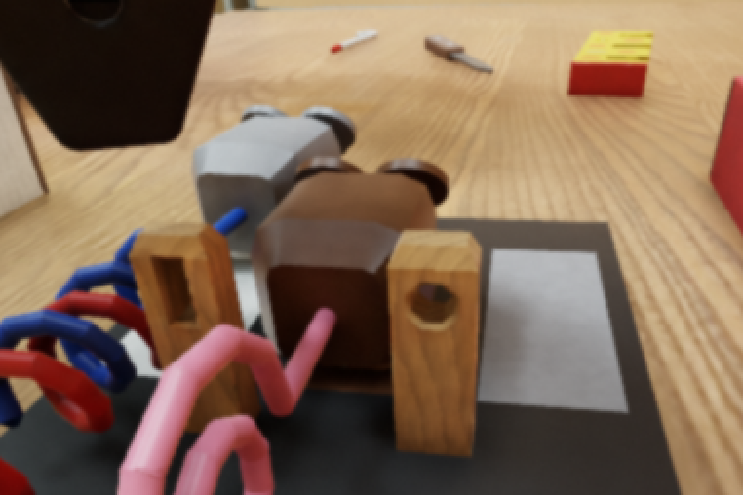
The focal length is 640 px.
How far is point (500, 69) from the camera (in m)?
0.511
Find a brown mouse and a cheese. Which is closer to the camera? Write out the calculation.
Brown mouse: pixel (326, 262), depth ≈ 13.8 cm
Cheese: pixel (613, 75), depth ≈ 40.9 cm
Comparison: 13.8 < 40.9
Answer: brown mouse
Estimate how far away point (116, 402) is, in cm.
15.5
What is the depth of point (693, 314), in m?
0.188
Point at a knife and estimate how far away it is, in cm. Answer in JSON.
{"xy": [453, 51], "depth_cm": 53.9}
